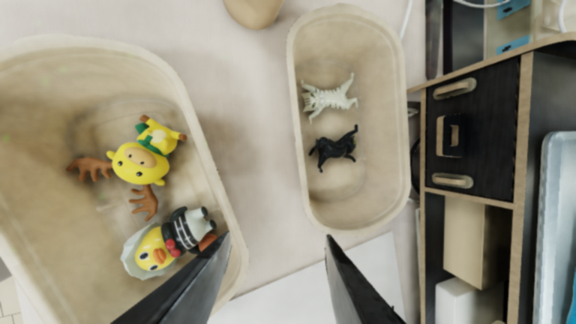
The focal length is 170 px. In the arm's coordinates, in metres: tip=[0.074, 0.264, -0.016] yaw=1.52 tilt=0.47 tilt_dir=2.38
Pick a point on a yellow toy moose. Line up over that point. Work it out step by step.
Yellow toy moose: pixel (141, 154)
Spot straight below the gripper: (261, 203)
Offset right in the image ≈ -0.088 m
Offset up in the image ≈ 0.050 m
Image right, in the arm's axes = (cos(yaw), sin(yaw)) = (cos(1.52), sin(1.52)) = (0.051, 0.999)
Image up, in the arm's axes = (-sin(yaw), cos(yaw)) = (-0.999, 0.051)
Move = offset right × image right + offset up × image up = -0.088 × (0.051, 0.999) + 0.050 × (-0.999, 0.051) = (-0.054, -0.085) m
Goal = tip + move = (0.074, 0.264) + (-0.054, -0.085) = (0.020, 0.179) m
Length of the move = √((-0.054)² + (-0.085)²) = 0.101 m
Already lined up (within 0.02 m)? 0.101 ≥ 0.02, so no
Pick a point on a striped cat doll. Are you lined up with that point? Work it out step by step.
Striped cat doll: pixel (318, 97)
Spot straight below the gripper: (261, 203)
Offset right in the image ≈ 0.051 m
Offset up in the image ≈ 0.105 m
Image right, in the arm's axes = (cos(yaw), sin(yaw)) = (cos(1.52), sin(1.52)) = (0.051, 0.999)
Image up, in the arm's axes = (-sin(yaw), cos(yaw)) = (-0.999, 0.051)
Move = offset right × image right + offset up × image up = 0.051 × (0.051, 0.999) + 0.105 × (-0.999, 0.051) = (-0.102, 0.056) m
Goal = tip + move = (0.074, 0.264) + (-0.102, 0.056) = (-0.028, 0.320) m
Length of the move = √((-0.102)² + 0.056²) = 0.116 m
Lined up (within 0.02 m)? 0.116 ≥ 0.02, so no
